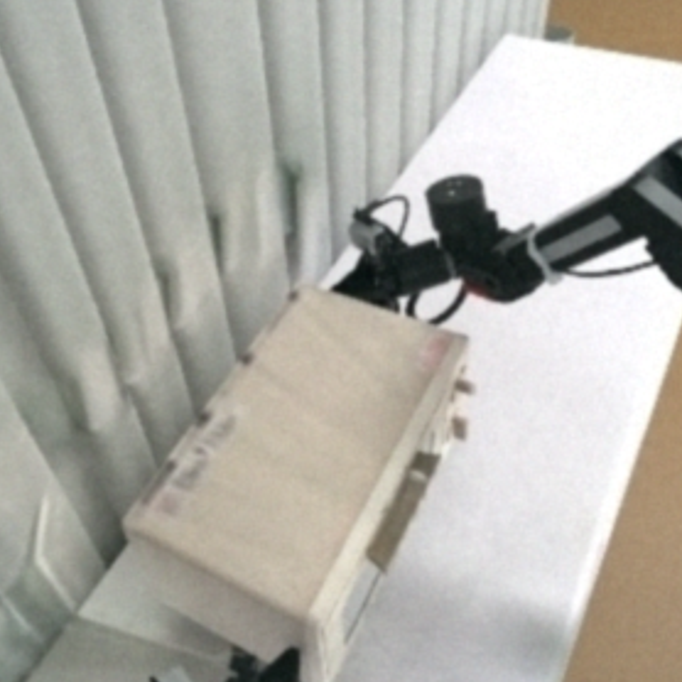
width of the beige rectangular box in scene: 235 mm
camera-to-beige rectangular box distance: 803 mm
the beige rectangular box span: 381 mm
